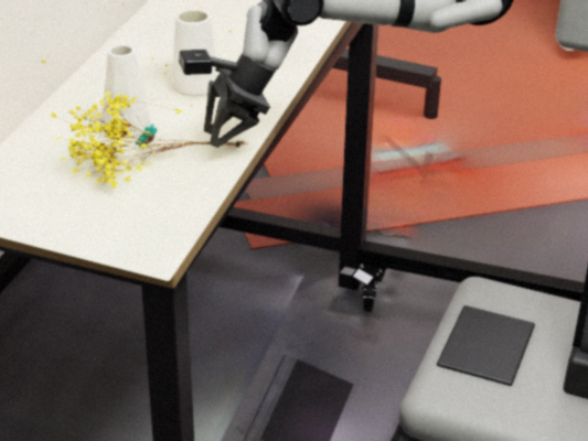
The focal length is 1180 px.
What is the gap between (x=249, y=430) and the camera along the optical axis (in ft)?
7.940

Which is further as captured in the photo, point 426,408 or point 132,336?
point 132,336

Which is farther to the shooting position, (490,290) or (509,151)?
(509,151)

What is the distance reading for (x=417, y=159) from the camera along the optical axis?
3.300m

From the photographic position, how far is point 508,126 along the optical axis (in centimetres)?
346.1

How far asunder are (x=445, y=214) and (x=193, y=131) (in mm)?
1338

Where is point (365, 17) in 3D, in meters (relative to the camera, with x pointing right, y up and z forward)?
(0.105, 0.298, 1.723)

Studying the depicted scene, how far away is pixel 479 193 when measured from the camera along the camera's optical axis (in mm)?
3160

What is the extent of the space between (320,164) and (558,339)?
3.586 ft

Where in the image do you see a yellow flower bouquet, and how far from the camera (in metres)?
[126,125], 1.721 metres

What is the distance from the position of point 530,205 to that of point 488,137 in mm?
360

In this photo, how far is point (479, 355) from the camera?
2.300 m

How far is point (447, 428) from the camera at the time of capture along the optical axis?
7.137 ft

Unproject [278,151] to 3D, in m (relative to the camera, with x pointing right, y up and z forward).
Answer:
(-0.044, 0.195, 3.325)

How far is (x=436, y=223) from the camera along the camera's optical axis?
10.012 feet

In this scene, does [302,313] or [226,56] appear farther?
[302,313]

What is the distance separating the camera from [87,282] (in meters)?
2.822

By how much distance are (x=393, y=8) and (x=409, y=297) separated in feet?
3.890
